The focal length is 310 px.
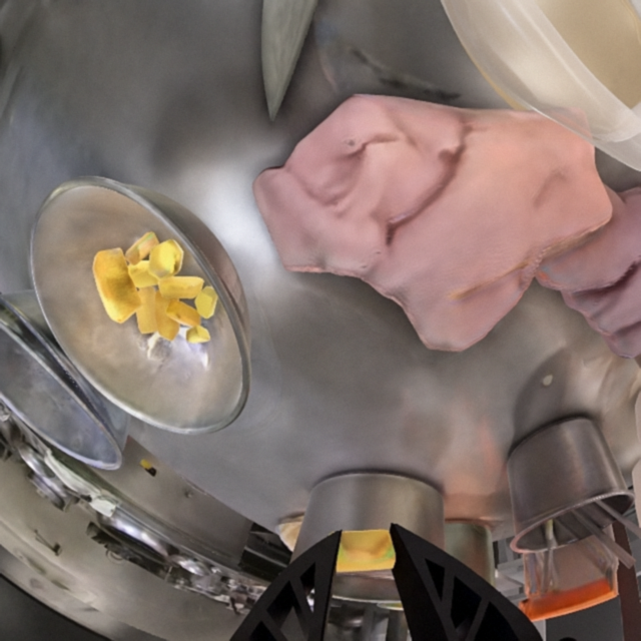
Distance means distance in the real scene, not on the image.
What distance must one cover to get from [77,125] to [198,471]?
16.60 inches

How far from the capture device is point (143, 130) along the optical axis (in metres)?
0.152

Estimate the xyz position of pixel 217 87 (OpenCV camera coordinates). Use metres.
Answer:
(-0.057, -0.129, 0.133)

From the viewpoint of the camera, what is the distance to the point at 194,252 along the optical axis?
11.6 centimetres

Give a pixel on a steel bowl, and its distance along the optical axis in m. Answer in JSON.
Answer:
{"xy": [42, 389], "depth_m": 0.283}

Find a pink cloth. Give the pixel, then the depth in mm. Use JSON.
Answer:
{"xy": [495, 176], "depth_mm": 93}

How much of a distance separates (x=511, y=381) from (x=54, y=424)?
496 millimetres

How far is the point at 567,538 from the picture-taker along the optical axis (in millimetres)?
183

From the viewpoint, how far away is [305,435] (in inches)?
10.80

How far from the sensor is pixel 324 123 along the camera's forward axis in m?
0.126

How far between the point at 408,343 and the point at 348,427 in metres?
0.101

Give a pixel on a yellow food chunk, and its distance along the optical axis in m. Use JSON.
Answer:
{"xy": [352, 550], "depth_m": 0.077}

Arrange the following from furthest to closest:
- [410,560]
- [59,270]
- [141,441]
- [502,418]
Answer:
1. [141,441]
2. [502,418]
3. [59,270]
4. [410,560]

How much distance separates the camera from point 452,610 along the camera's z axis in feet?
0.182

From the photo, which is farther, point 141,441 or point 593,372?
point 141,441

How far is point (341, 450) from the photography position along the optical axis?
0.277 m

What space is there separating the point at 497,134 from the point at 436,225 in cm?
5.0

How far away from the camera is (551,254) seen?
0.126 metres

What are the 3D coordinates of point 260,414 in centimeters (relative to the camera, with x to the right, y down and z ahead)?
(-5.4, 8.4, 27.0)

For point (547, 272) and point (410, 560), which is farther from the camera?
point (547, 272)
